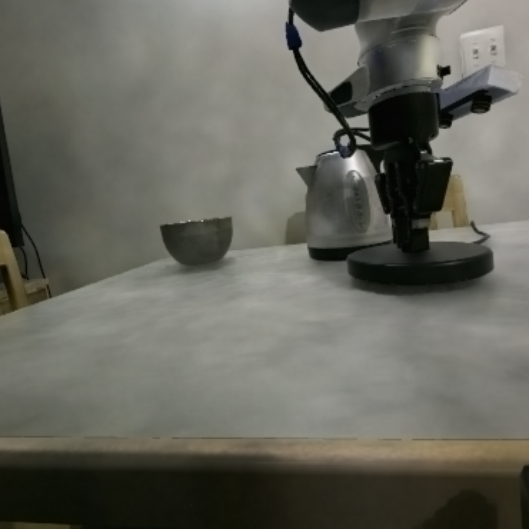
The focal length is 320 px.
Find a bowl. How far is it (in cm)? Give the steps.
Location: (206, 243)
Edge pixels: (166, 247), (231, 238)
Size in pixels = sqrt((231 - 166)**2 + (247 - 238)**2) = 66 px
Physical size ~ 13.8 cm
Depth = focal length * physical size / size in pixels = 320 * 13.8 / 66 = 66.9 cm
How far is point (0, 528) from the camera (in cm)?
30.4
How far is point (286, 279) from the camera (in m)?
0.462
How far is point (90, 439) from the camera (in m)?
0.161
